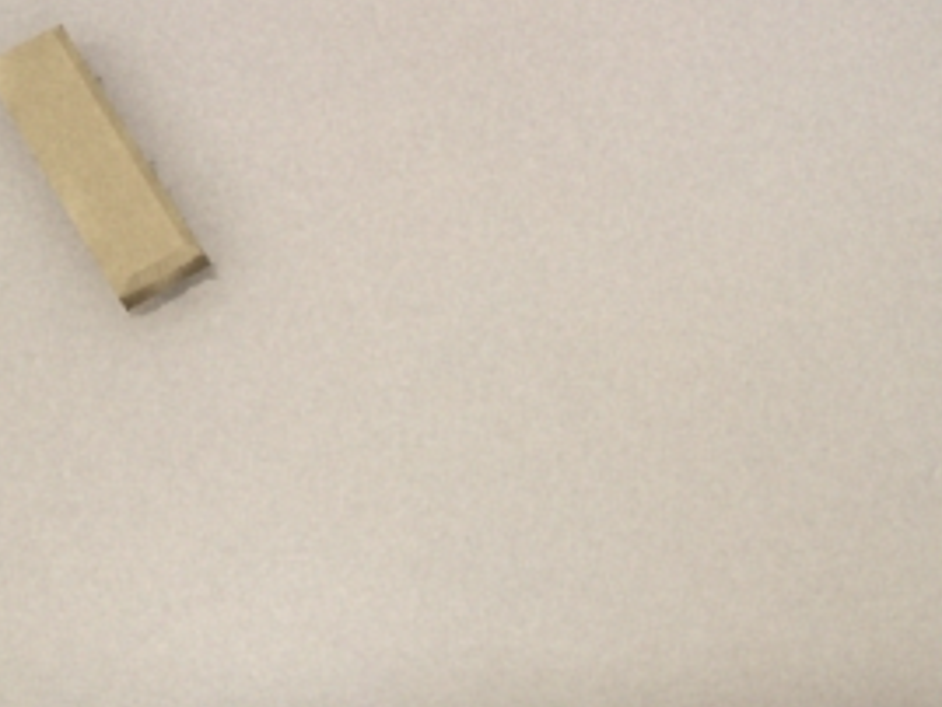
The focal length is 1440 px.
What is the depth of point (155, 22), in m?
0.18
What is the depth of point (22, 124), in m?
0.17
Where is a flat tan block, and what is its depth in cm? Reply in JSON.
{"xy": [33, 82], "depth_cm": 17.2}
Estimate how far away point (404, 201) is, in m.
0.17
